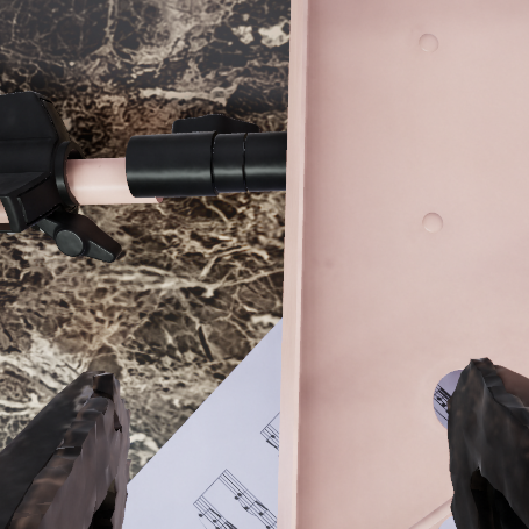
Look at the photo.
Query: Are the jaws nearer the spot at (91, 136) or the spot at (202, 367)?
Result: The spot at (202, 367)
Query: Is it a move to the right to line the TCP up with the spot at (116, 301)? True or false?
Result: False
Query: Looking down the gripper's axis, how far ahead of the tips is the spot at (116, 301)?
Result: 186 mm
